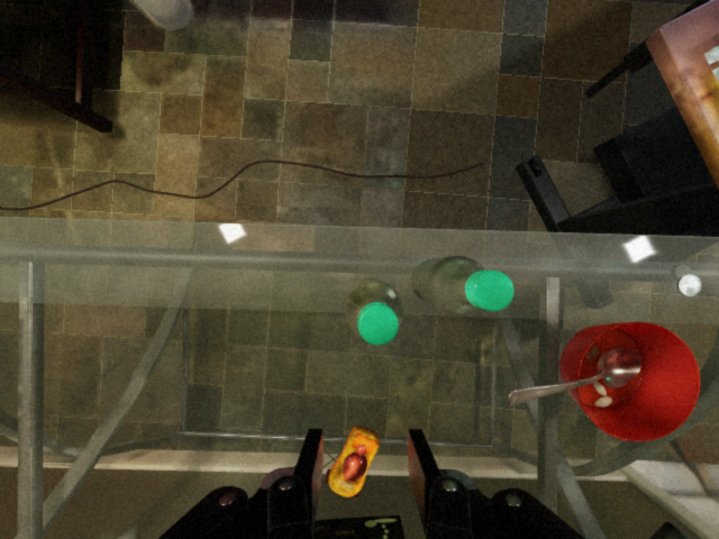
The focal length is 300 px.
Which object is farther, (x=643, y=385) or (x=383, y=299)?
(x=643, y=385)

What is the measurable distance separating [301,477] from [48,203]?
60.29 inches

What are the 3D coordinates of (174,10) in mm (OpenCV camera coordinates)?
(-635, -890, 1025)

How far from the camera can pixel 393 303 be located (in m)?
0.23

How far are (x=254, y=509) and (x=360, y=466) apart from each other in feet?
0.84

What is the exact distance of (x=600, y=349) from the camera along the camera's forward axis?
341mm

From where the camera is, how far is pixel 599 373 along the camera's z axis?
309 millimetres

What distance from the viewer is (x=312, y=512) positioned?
11.2cm

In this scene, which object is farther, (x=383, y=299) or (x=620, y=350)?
(x=620, y=350)

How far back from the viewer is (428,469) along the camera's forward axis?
0.11m

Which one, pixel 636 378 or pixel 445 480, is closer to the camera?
pixel 445 480

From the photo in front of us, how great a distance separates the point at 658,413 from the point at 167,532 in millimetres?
438

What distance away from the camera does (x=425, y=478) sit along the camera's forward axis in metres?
0.11

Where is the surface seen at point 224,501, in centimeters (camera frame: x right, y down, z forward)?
(-4.3, 7.4, 9.6)

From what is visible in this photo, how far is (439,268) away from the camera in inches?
9.47

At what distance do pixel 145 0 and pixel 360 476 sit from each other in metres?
1.44

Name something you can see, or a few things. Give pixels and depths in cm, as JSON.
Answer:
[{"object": "silver spoon", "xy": [625, 370], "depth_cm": 33.9}, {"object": "small yellow toy", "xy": [353, 481], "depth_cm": 32.2}, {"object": "red bowl", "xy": [665, 380], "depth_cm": 31.9}, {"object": "bottle", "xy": [370, 307], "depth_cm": 18.3}]

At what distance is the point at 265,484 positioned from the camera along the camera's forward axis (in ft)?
0.36
